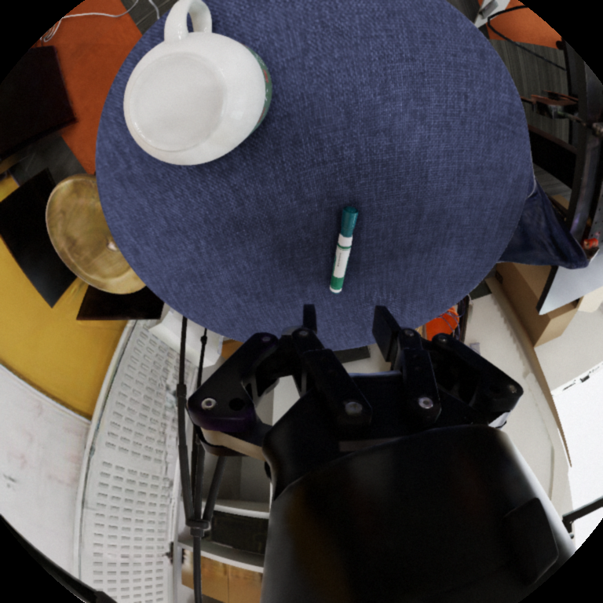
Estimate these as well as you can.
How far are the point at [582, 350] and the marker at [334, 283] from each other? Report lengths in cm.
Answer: 165.1 cm
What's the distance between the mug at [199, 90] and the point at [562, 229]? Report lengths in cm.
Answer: 47.5 cm
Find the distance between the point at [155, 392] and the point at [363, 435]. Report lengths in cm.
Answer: 140.8 cm
